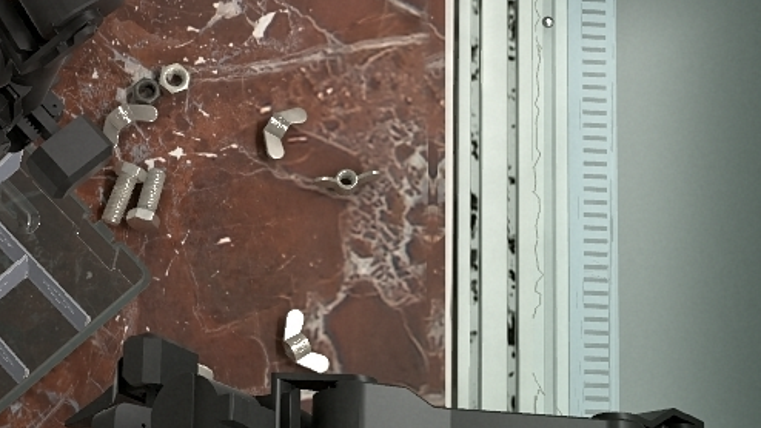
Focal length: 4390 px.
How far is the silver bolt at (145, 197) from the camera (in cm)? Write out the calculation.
Physical span ≈ 5.1 cm
Edges: (141, 230), (149, 169)
Span in pixels = √((149 - 141)² + (230 - 169)²) = 62 px
Distance from the camera = focal length · physical span / span in pixels = 4390 · 5.1 / 62 = 361.1 cm
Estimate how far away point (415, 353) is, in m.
3.498
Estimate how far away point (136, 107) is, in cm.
354.3
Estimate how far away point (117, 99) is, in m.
3.556
